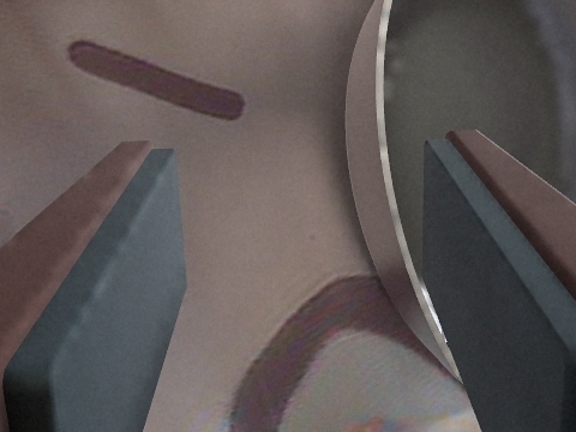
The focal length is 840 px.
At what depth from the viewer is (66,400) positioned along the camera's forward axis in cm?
5.5

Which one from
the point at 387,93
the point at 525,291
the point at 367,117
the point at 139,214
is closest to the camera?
the point at 525,291

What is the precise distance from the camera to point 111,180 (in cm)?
9.0

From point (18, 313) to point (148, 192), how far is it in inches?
1.25

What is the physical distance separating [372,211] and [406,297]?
0.019 meters

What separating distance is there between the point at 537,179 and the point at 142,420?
4.6 centimetres

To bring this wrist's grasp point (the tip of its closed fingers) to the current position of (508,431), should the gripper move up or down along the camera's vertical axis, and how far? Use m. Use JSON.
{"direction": "down", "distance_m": 0.017}

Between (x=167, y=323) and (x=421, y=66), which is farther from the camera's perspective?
(x=421, y=66)

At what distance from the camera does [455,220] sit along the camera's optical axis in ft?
0.287

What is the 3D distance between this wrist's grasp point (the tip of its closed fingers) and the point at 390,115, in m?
0.097

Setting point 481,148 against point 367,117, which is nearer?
point 481,148

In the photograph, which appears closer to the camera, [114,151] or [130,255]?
[130,255]

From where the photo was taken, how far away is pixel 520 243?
0.070m

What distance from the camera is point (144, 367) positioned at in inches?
3.22

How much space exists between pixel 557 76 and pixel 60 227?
16.7 cm

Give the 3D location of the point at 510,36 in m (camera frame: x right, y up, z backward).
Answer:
(0.056, 0.045, -0.211)

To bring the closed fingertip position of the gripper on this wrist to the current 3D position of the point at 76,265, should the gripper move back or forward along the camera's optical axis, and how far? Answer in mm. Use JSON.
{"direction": "back", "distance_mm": 41}

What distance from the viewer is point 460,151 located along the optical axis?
0.100 meters

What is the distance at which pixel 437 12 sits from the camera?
0.673ft

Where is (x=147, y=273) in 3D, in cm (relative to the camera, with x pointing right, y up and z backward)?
(-1.4, -0.6, -8.5)

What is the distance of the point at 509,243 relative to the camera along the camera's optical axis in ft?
0.230

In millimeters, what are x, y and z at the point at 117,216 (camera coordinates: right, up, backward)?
(-16, 0, -81)

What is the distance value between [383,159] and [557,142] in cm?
8.0

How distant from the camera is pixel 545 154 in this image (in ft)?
0.698

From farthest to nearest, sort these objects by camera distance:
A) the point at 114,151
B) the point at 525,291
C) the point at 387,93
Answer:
1. the point at 387,93
2. the point at 114,151
3. the point at 525,291

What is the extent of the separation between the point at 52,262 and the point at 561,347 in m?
0.039

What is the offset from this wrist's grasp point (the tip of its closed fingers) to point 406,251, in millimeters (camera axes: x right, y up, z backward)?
(20, -6, -43)
